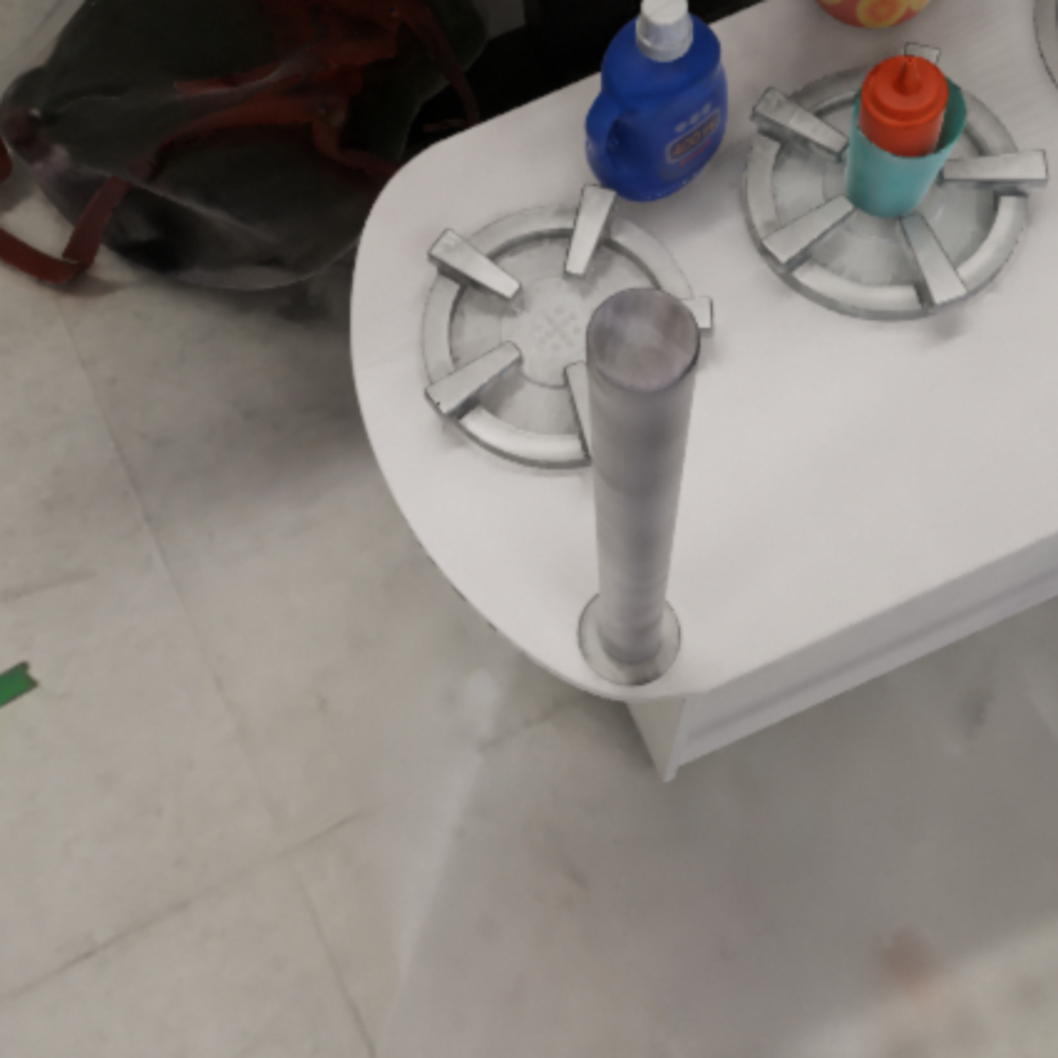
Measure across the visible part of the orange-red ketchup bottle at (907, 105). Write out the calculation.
Actual size ≈ 3.4 cm
Edges: (862, 95), (943, 113)
Apparent size = √((943 − 862)² + (113 − 95)²) = 83 px
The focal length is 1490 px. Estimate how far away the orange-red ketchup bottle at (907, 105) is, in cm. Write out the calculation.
Depth = focal length × actual size / apparent size = 1490 × 3.4 / 83 = 61.0 cm
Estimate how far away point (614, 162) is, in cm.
69.6
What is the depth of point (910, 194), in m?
0.68
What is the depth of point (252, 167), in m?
1.02
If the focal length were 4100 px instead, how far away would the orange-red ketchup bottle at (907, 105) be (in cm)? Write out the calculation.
Depth = focal length × actual size / apparent size = 4100 × 3.4 / 83 = 168.0 cm
